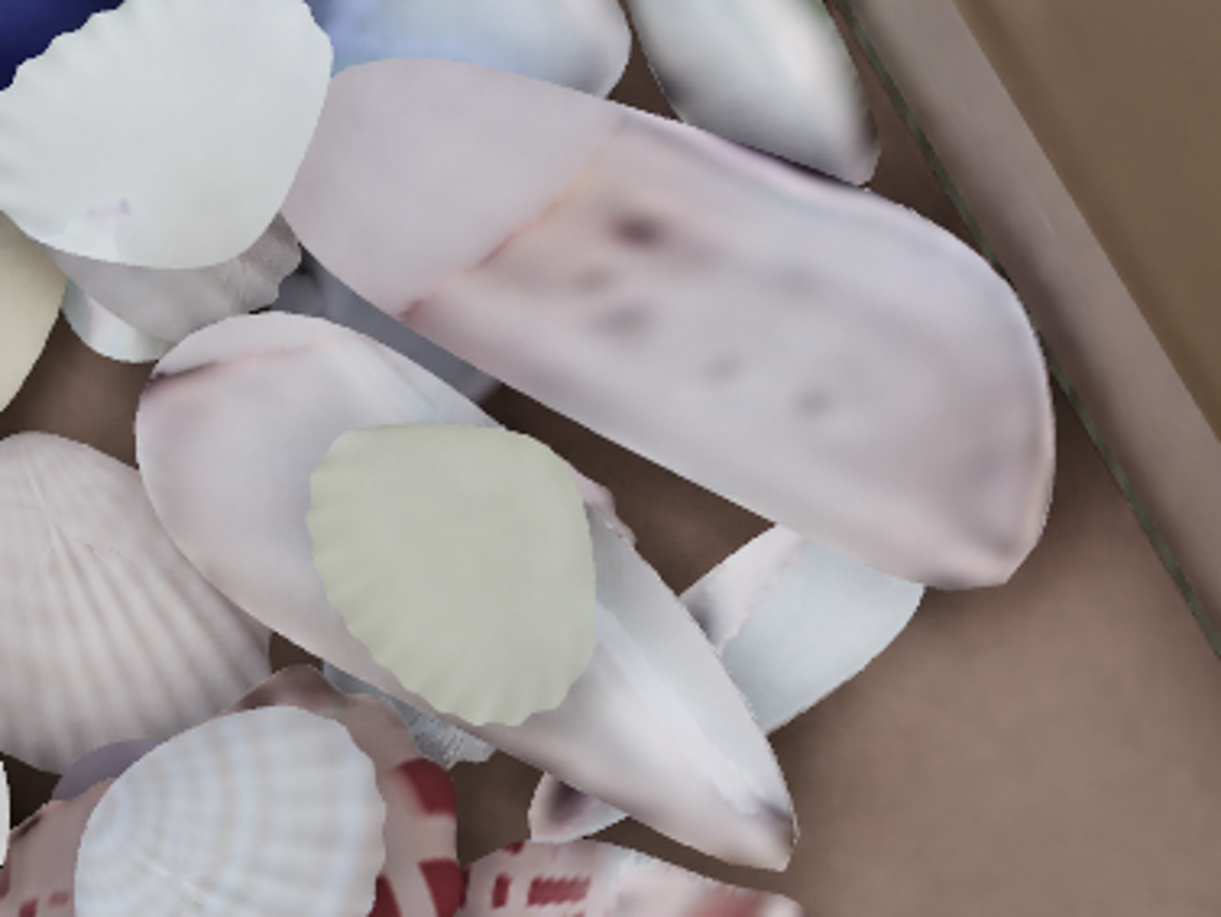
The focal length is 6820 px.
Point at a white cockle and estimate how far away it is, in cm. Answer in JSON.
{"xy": [276, 814], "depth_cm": 46.4}
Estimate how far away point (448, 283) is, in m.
0.48
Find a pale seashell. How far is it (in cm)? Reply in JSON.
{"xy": [749, 319], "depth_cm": 48.6}
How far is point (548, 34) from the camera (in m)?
0.49
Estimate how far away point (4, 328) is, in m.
0.48
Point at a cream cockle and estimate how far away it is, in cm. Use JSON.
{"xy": [416, 565], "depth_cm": 47.5}
